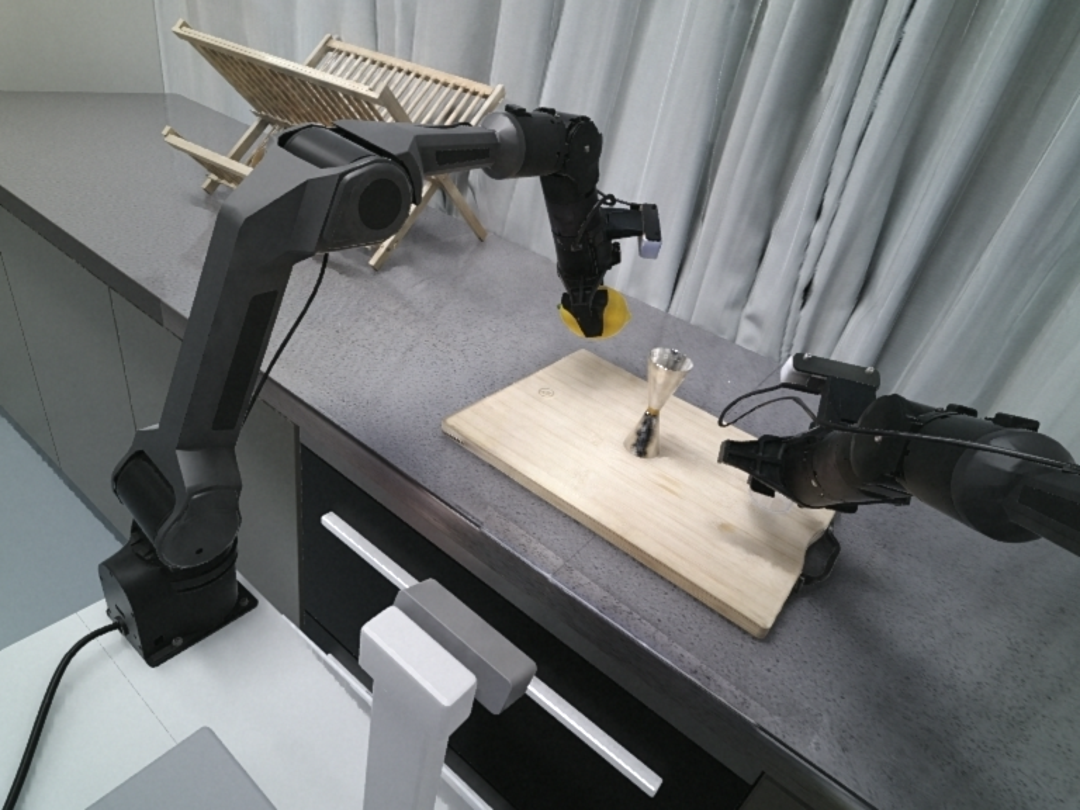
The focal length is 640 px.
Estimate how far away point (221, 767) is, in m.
0.418
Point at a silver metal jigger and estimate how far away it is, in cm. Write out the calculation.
Location: (647, 432)
Opposite edges: (633, 455), (674, 350)
Span in the image = √((674 - 633)² + (455 - 350)²) = 113 px
Physical span ≈ 12.1 cm
Depth = focal length · physical span / span in the image = 640 · 12.1 / 113 = 68.5 cm
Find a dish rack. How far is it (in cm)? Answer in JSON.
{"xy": [253, 79], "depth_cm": 105.0}
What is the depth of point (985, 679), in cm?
54.7
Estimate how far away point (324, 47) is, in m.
1.234
